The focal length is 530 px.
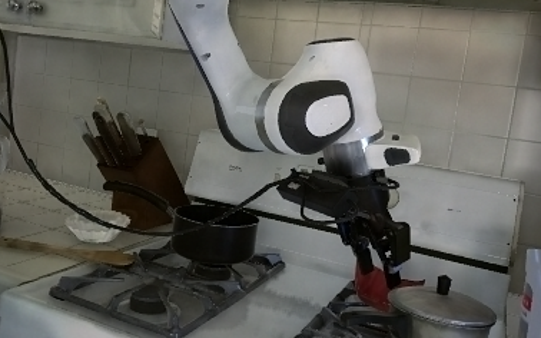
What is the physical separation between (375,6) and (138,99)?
72.0 centimetres

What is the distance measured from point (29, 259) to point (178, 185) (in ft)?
1.446

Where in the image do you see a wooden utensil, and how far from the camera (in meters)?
[112,259], 1.049 meters

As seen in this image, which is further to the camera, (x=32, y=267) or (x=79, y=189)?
(x=79, y=189)

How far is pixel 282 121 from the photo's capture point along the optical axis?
604 millimetres

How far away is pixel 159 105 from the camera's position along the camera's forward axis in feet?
4.880

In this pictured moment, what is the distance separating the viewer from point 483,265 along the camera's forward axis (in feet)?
3.672

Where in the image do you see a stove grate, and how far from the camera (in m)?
(264, 258), 1.221 m

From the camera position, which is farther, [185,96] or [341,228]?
[185,96]

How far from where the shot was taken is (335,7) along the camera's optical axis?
1.261 metres

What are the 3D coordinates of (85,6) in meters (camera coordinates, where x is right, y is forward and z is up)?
(-0.425, 1.183, 0.373)

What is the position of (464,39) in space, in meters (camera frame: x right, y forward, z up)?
(0.430, 1.155, 0.288)

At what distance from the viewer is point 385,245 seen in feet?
2.414

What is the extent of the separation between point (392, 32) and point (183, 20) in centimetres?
73.2

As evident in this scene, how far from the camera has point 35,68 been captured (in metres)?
1.662

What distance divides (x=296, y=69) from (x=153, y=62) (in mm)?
933

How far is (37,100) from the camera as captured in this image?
166.9 centimetres

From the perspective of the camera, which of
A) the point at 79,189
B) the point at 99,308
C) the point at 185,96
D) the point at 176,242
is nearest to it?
the point at 99,308

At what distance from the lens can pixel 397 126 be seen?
48.48 inches
